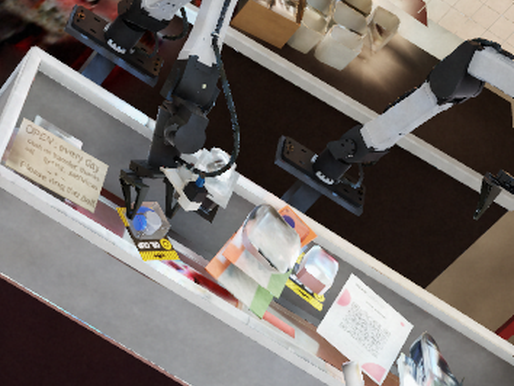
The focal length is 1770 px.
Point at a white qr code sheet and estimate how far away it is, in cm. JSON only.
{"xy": [353, 321], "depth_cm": 333.9}
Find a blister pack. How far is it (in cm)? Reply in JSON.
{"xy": [275, 259], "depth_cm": 316.0}
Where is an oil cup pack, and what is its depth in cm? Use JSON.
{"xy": [150, 216], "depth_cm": 315.0}
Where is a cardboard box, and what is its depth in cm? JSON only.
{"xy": [254, 12], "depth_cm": 390.1}
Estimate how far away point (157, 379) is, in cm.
329.4
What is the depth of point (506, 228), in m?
4.679
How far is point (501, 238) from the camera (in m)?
4.703
